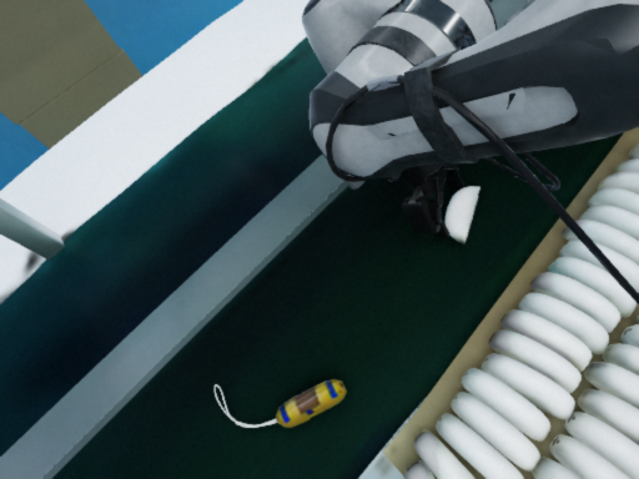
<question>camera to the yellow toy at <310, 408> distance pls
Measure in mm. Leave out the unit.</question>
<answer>457</answer>
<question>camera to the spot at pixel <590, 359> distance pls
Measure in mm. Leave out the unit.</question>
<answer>420</answer>
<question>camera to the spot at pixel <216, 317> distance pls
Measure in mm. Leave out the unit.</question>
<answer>589</answer>
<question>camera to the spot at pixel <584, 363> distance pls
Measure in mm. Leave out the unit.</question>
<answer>402</answer>
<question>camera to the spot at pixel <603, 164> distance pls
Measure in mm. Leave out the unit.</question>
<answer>537</answer>
